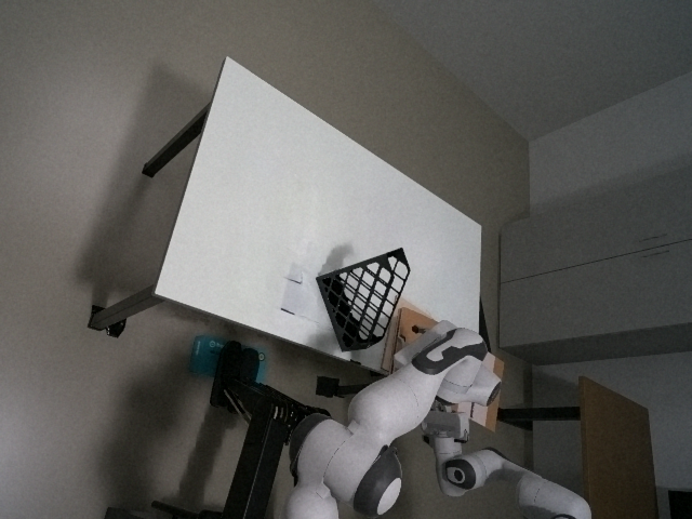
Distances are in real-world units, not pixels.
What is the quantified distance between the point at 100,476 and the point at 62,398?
288 mm

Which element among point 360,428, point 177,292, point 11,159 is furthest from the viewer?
point 11,159

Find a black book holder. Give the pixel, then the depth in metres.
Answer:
[350, 330], 1.611 metres

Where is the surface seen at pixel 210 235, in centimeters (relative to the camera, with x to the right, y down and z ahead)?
(-35.6, -6.4, 137.0)

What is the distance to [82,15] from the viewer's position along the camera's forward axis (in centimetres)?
206.8

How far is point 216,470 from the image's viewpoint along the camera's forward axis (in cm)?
199.1

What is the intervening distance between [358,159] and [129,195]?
91.0cm

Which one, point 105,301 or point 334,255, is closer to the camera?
point 334,255

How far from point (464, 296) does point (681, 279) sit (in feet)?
4.601

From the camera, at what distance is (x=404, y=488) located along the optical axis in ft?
8.525

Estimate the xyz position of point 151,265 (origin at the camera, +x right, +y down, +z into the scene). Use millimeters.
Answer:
(-749, 23, 2013)

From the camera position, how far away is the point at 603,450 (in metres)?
2.521

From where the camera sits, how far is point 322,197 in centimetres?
167.1

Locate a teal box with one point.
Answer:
(203, 358)

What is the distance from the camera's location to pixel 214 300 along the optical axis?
1334 millimetres

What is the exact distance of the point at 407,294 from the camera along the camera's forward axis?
1.828 meters

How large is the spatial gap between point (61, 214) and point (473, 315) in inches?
61.75

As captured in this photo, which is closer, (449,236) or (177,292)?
(177,292)

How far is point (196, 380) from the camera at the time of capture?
6.634ft
